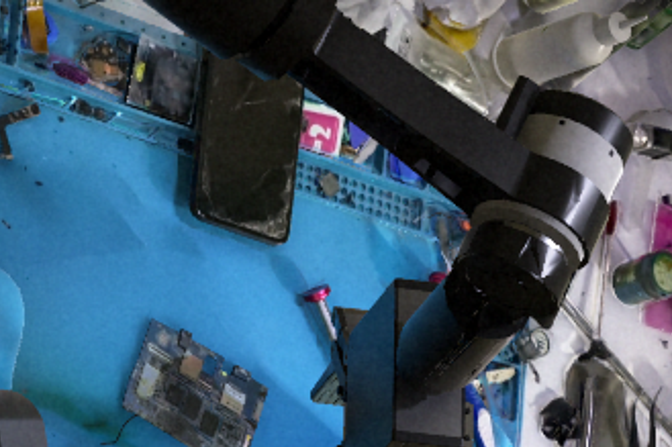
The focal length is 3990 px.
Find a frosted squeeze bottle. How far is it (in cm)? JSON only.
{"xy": [574, 39], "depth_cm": 252.2}
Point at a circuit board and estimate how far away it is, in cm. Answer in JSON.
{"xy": [178, 372], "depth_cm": 236.2}
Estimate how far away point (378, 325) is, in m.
2.159
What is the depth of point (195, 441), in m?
2.360
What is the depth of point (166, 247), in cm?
237.7
